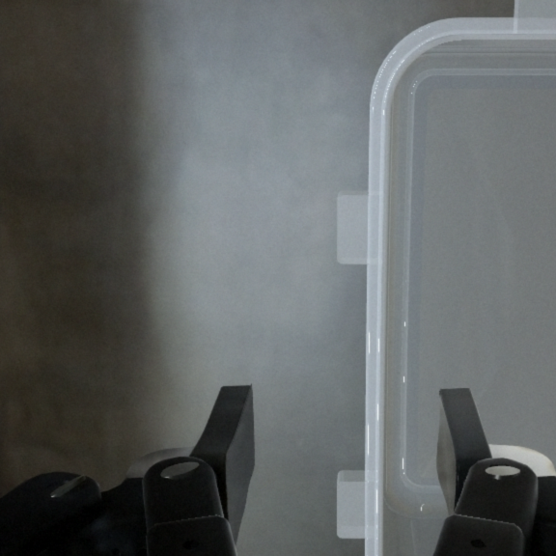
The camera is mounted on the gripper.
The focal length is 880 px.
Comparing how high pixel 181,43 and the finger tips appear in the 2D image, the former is higher.
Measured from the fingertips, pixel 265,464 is 12.3 cm away.
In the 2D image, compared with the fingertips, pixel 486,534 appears lower.
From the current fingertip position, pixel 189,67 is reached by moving 5.1 cm to the left, 7.4 cm up and 9.8 cm forward.
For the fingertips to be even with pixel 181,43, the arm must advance 9.7 cm.
